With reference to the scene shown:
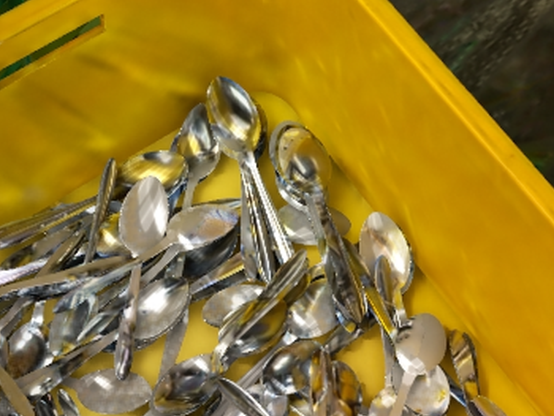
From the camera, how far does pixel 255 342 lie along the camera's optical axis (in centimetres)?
178.9

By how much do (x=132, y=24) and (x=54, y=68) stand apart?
7.1cm

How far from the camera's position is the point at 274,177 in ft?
6.254

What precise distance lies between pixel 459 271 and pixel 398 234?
77 millimetres

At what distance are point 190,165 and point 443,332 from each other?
0.264 meters

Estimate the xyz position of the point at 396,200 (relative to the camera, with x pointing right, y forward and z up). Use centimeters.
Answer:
(9.7, 183.2, 0.6)

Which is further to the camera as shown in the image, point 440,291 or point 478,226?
point 440,291

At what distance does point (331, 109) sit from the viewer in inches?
73.15

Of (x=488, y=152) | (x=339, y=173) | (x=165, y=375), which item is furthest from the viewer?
(x=339, y=173)

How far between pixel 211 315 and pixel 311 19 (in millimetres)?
252

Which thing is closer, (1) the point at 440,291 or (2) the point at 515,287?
(2) the point at 515,287

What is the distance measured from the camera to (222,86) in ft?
6.141

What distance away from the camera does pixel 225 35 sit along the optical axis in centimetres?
186.4

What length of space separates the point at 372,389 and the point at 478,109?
0.926 feet

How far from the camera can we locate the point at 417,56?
167.0 cm

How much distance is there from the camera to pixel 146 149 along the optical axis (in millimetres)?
1920

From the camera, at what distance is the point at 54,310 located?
180.5 centimetres

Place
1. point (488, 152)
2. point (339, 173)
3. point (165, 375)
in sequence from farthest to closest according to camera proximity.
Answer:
point (339, 173), point (165, 375), point (488, 152)

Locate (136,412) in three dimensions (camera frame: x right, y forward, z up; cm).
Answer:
(-11.2, 180.5, -16.3)

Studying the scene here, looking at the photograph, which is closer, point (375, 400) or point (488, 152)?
point (488, 152)

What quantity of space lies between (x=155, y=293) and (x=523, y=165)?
35.9cm

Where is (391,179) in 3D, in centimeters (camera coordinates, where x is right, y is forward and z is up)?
(9.2, 181.9, 2.3)

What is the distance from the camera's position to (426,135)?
1712mm
